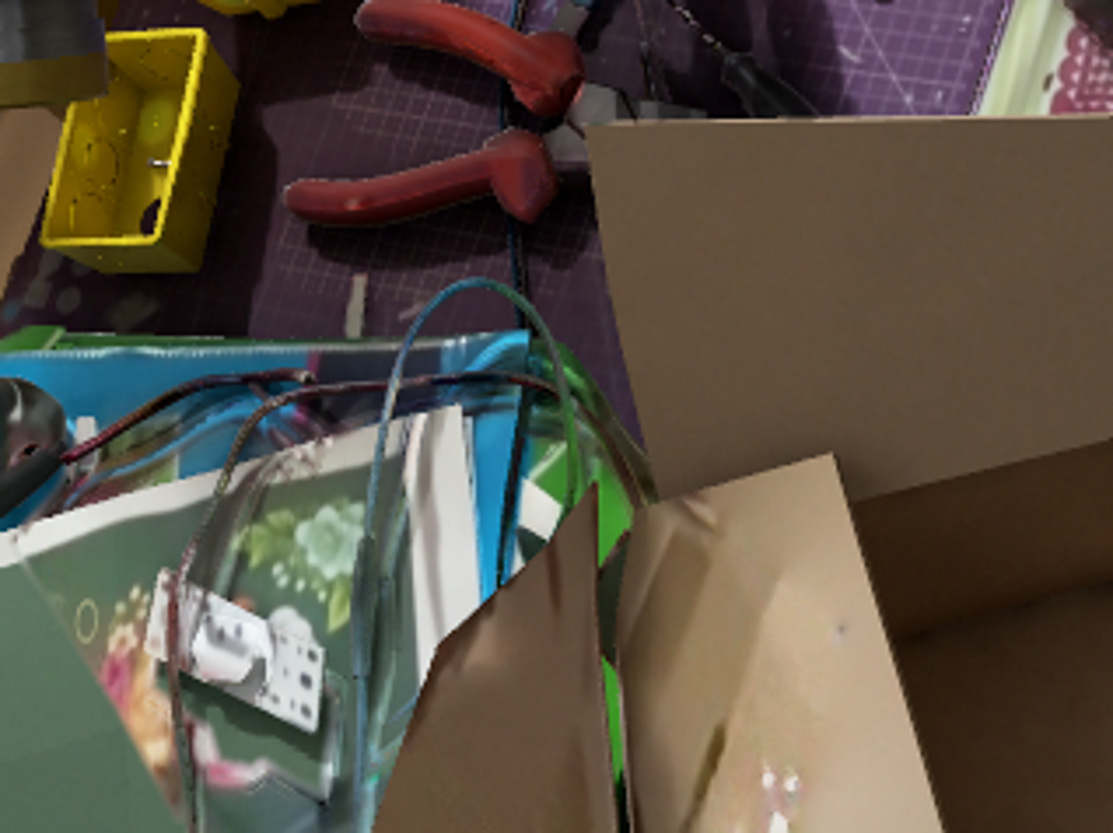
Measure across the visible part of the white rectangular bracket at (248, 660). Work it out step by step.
Real size ≈ 3.3 cm
Opposite edges: (231, 695), (267, 623)
Size in pixels = √((267 - 231)² + (695 - 623)²) = 80 px
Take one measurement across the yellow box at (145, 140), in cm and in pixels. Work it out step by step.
Real size ≈ 11.2 cm
Opposite edges: (113, 272), (173, 28)
Size in pixels = √((173 - 113)² + (272 - 28)²) = 251 px
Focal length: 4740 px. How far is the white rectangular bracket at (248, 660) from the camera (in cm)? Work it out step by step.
Distance = focal length × real size / size in pixels = 4740 × 3.3 / 80 = 195.5 cm
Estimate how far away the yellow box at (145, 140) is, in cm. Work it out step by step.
Distance = focal length × real size / size in pixels = 4740 × 11.2 / 251 = 211.5 cm
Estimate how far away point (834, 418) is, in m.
1.738
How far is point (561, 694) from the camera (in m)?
1.746
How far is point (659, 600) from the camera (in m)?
1.748
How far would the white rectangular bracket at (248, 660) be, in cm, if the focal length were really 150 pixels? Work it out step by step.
Distance = focal length × real size / size in pixels = 150 × 3.3 / 80 = 6.2 cm
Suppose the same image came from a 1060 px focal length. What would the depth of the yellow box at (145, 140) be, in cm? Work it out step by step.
Distance = focal length × real size / size in pixels = 1060 × 11.2 / 251 = 47.3 cm
